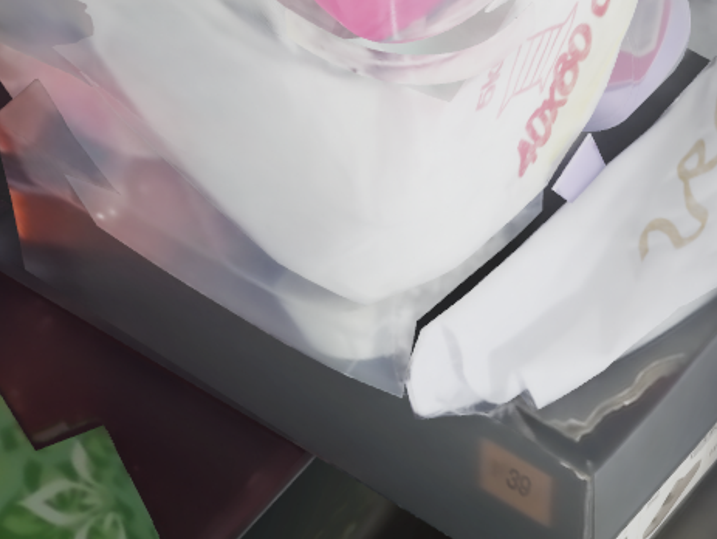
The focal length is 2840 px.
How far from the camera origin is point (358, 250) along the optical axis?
3.815 ft

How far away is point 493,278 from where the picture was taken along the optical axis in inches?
47.42

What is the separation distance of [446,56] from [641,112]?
252mm

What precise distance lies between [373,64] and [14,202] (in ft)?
1.070

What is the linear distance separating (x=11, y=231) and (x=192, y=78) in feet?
0.923

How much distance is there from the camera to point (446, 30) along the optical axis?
108.9 cm

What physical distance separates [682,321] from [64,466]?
321 millimetres

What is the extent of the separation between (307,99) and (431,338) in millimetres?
129

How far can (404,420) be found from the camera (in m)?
1.254

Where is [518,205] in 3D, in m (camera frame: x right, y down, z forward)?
(0.068, -0.027, 1.206)

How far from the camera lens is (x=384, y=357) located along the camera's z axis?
47.73 inches

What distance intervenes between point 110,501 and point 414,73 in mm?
363

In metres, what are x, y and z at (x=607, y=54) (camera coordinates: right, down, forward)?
(0.106, -0.091, 1.197)

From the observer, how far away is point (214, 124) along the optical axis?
119.4cm

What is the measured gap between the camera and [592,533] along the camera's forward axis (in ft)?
4.020

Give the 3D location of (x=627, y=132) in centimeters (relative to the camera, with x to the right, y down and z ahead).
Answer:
(12.3, -6.3, 129.4)

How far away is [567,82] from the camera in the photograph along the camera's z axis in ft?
3.837

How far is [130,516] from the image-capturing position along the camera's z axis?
53.06 inches
